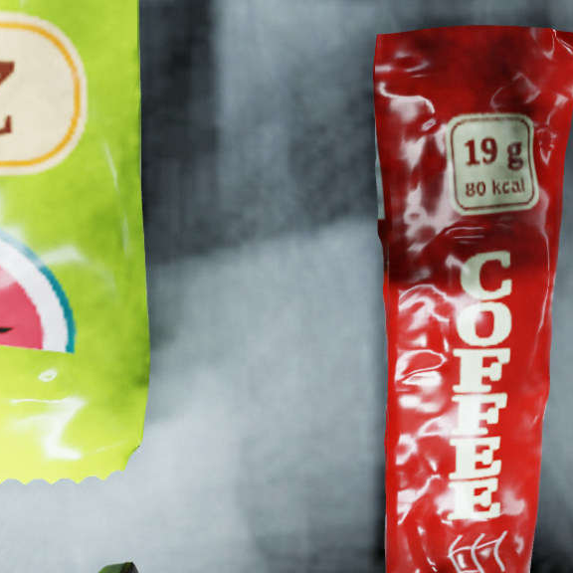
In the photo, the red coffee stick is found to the right of the gripper.
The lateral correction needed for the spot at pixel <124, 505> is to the left.
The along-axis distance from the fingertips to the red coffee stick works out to 3.2 centimeters.
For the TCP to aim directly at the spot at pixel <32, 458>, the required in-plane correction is 4.7 centimeters left and 1.2 centimeters up.
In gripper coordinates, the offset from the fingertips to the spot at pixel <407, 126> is 0.9 centimeters right, 5.8 centimeters up and 3.4 centimeters forward.
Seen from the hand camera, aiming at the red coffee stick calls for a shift up.
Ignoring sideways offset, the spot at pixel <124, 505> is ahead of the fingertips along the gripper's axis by 3.4 centimeters.
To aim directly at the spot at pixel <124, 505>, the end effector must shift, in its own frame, down.
